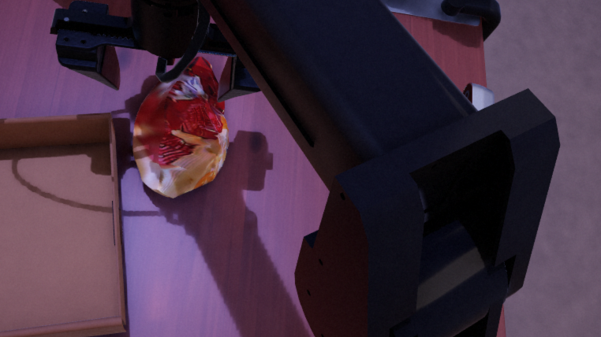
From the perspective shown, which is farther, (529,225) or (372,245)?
(529,225)

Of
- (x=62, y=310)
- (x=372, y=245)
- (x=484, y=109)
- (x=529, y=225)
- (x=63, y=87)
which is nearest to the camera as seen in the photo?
(x=372, y=245)

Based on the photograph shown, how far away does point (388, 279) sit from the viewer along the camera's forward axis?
0.21 metres

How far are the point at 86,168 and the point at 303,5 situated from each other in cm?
41.4

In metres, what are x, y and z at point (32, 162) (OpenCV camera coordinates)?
(-0.255, -0.006, 0.582)

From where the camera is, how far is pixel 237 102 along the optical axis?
0.65m

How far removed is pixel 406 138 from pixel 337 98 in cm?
2.9

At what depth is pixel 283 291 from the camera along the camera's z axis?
0.59 meters

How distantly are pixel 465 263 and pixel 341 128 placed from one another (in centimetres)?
8.3

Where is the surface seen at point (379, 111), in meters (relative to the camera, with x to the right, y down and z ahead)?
(0.028, -0.020, 0.214)

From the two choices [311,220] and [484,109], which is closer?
[484,109]

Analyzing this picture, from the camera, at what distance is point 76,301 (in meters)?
0.55

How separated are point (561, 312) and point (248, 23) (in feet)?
4.69

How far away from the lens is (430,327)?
24.3cm

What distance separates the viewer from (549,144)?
0.708ft

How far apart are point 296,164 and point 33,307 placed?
0.28 metres

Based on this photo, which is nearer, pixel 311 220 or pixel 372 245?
pixel 372 245

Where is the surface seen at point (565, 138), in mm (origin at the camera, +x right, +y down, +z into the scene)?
(715, -80, 1638)

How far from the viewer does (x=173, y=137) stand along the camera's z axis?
0.59m

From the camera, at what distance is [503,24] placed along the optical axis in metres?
1.73

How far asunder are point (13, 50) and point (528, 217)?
558 millimetres

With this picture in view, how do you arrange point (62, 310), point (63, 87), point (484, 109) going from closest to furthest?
point (484, 109) < point (62, 310) < point (63, 87)

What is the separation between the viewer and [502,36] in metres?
1.72
